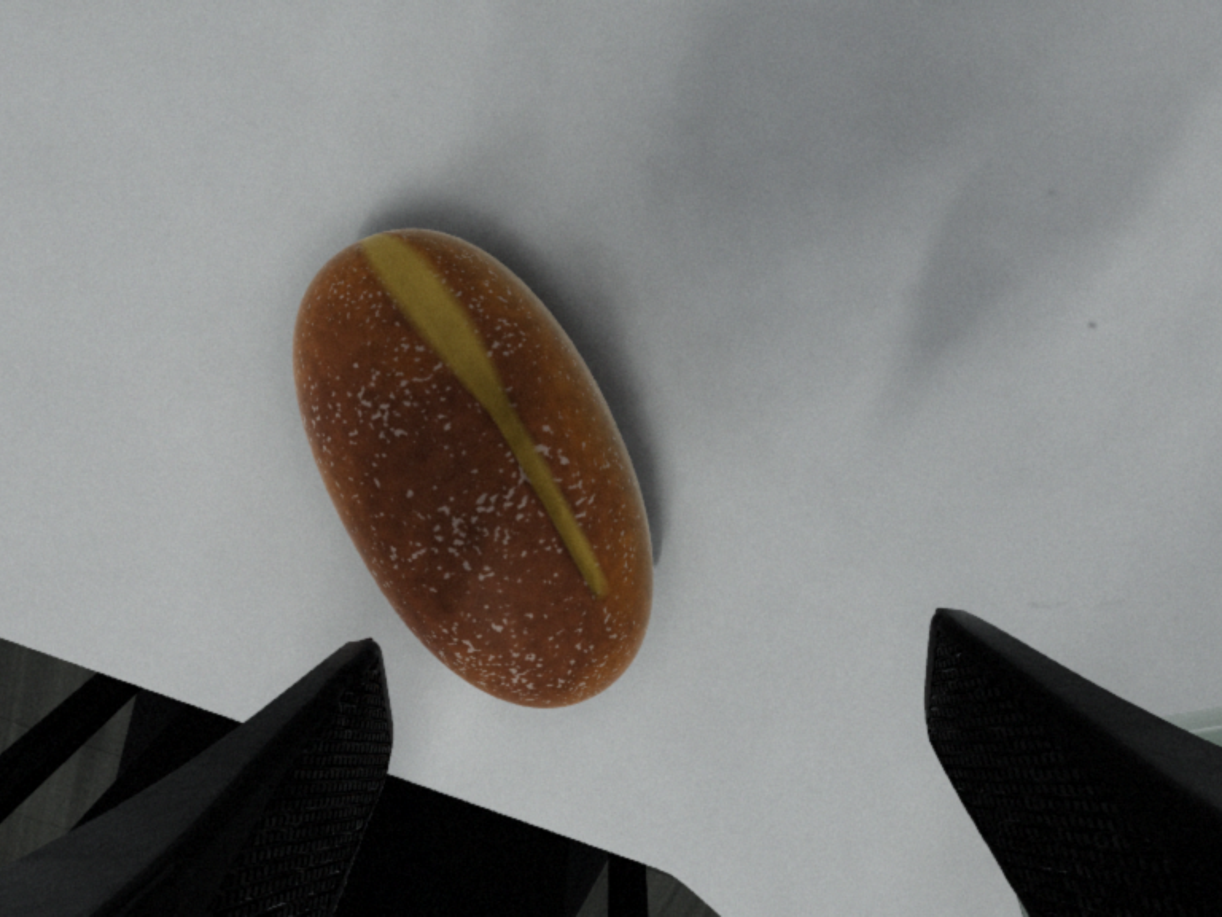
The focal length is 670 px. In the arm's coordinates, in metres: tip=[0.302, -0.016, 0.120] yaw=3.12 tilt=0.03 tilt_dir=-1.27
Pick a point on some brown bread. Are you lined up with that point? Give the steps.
Brown bread: at (459, 365)
Going straight down, the gripper lands at: (643, 552)
Offset right in the picture ~ -0.034 m
Offset up in the picture ~ 0.048 m
Picture right, in the arm's axes = (cos(yaw), sin(yaw)) = (cos(3.12), sin(3.12)) = (-1.000, 0.022)
Picture up, in the arm's axes = (-sin(yaw), cos(yaw)) = (-0.022, -1.000)
Move = offset right * picture right + offset up * picture up = -0.034 * (-1.000, 0.022) + 0.048 * (-0.022, -1.000) = (0.033, -0.049) m
Target = tip + move = (0.302, -0.016) + (0.033, -0.049) = (0.335, -0.065) m
Length of the move = sqrt(0.033**2 + (-0.049)**2) = 0.059 m
Lined up (within 0.02 m)? 0.059 >= 0.02, so no
